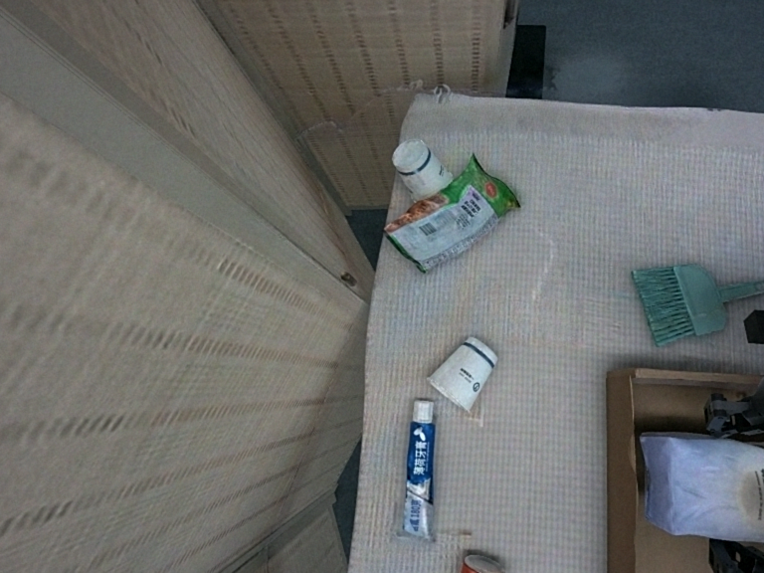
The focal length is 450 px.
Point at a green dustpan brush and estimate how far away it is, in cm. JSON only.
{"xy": [706, 298], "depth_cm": 67.6}
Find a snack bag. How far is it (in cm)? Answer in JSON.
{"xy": [461, 222], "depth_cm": 68.8}
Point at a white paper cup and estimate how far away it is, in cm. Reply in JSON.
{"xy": [459, 373], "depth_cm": 62.3}
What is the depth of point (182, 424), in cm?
41.5
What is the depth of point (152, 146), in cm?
25.2
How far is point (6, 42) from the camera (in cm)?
17.3
